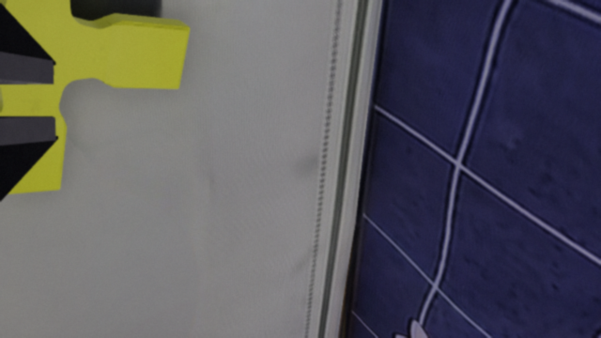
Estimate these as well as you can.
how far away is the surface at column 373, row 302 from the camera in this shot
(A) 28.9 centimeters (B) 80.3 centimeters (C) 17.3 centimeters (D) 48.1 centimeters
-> (D)
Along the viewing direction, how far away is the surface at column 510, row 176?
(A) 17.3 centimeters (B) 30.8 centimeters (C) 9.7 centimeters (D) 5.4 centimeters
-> (B)
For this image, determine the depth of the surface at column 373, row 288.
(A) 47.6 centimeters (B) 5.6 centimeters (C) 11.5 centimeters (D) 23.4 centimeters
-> (A)
